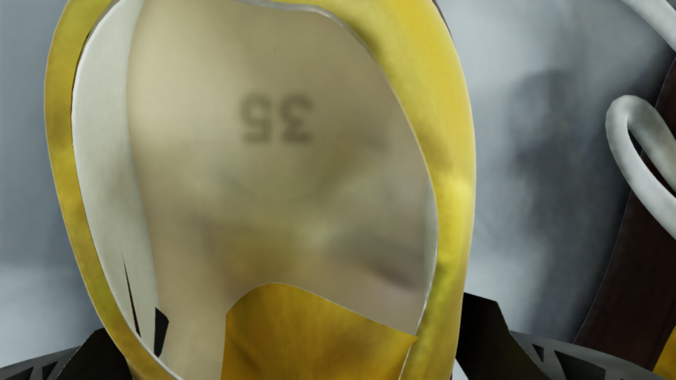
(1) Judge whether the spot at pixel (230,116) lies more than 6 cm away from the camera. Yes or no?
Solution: yes
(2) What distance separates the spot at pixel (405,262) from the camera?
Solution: 11.8 cm, roughly.
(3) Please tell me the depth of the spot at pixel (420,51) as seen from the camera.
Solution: The camera is 5.5 cm from the spot at pixel (420,51).
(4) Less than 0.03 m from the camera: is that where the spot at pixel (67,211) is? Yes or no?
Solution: no
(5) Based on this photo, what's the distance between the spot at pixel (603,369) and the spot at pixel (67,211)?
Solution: Straight line: 8.2 cm.
